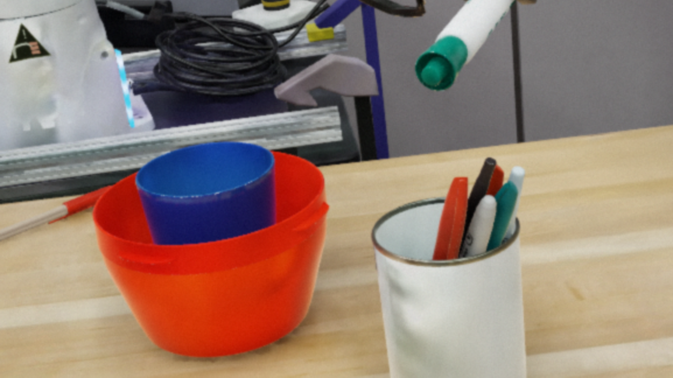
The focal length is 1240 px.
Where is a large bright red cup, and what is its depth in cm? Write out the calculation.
Pixel: (201, 306)
Edge pixels: (110, 275), (325, 240)
Span in the image = √((325 - 110)² + (275 - 240)²) = 218 px
Actual span ≈ 12.3 cm
Depth = focal length · actual span / span in the image = 1240 · 12.3 / 218 = 70.0 cm
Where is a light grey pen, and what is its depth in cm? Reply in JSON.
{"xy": [475, 232], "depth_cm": 58.4}
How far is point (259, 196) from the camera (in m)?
0.703
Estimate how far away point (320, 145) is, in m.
1.166
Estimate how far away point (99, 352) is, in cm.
73.2
